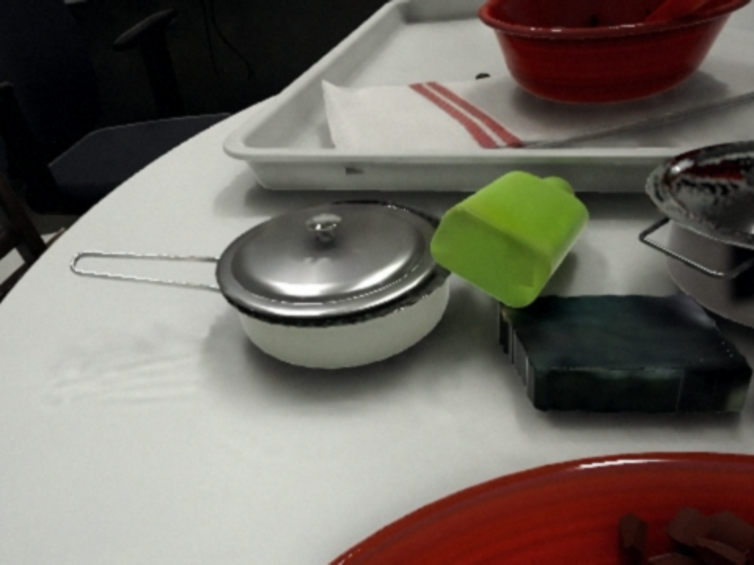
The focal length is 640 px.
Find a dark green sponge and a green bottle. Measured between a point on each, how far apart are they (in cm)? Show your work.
Dark green sponge: pixel (613, 357), depth ≈ 20.5 cm
Green bottle: pixel (501, 259), depth ≈ 22.4 cm
Difference across the image ≈ 4.4 cm
Depth difference = 22.4 - 20.5 = 1.9 cm
Distance = √(difference across the image² + depth difference²) = √(4.4² + 1.9²) = 4.8 cm
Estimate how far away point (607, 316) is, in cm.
22.3
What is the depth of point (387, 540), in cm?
15.5
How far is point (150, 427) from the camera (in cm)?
23.8
